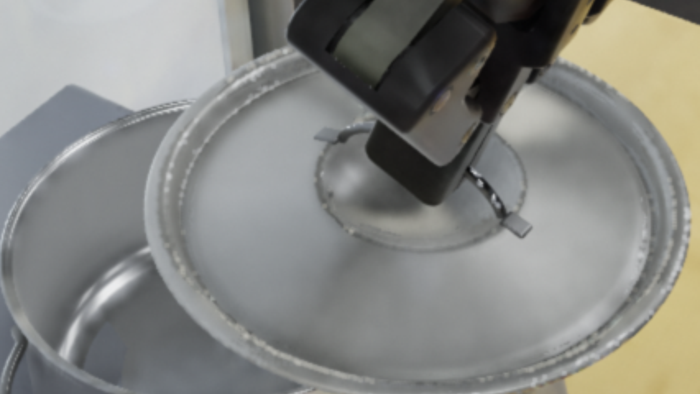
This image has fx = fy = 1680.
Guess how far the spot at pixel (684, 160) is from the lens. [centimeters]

I'd estimate 93.7 centimeters.

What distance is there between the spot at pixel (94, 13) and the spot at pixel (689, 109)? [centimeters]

It's about 36.2 centimeters.

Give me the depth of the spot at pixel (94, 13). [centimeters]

I'd say 80.5 centimeters.

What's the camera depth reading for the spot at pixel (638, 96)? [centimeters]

97.9 centimeters, roughly.

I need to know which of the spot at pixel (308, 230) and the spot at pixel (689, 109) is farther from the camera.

Looks like the spot at pixel (689, 109).

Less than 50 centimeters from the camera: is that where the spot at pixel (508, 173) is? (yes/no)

yes

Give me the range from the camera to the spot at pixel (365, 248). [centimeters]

36.1 centimeters or so.

